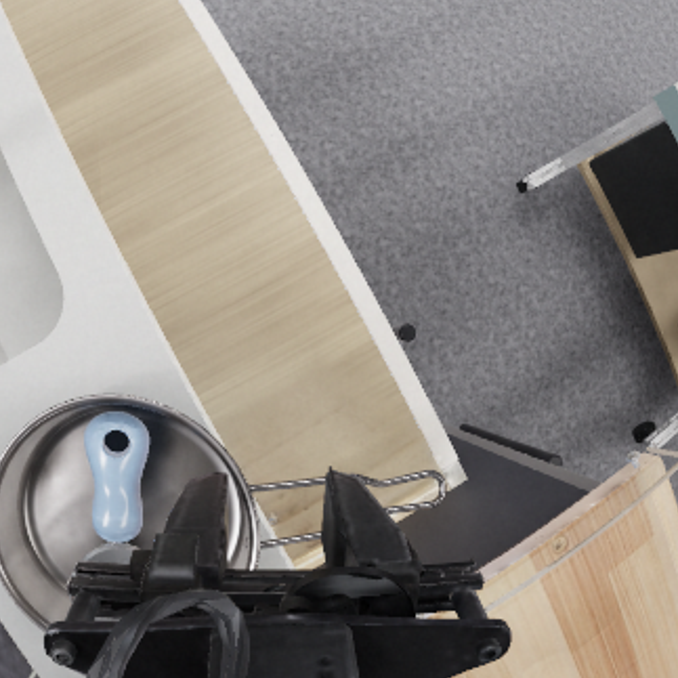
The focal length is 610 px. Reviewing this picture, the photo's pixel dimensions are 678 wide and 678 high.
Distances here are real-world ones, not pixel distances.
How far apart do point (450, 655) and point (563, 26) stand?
1.06 meters

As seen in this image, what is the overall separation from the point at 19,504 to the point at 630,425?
3.086 feet

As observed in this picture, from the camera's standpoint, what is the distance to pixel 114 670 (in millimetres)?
66

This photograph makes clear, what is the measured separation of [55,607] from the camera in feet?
0.64

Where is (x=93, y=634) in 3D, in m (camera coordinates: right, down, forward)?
(-0.049, 0.062, 0.108)

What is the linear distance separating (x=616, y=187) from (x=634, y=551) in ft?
2.17

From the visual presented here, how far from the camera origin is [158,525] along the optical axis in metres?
0.22

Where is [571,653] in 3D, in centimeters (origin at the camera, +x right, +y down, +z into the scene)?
(11.4, 14.8, 24.9)

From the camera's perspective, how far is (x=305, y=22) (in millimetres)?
835

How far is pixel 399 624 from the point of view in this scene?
117mm

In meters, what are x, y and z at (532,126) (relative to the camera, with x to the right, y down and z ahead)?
(0.315, -0.329, 0.895)

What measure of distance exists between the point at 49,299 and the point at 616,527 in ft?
1.01

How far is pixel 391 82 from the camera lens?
33.70 inches

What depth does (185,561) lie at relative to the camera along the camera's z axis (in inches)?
4.98

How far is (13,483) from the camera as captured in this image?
197 millimetres

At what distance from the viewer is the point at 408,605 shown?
0.418 ft
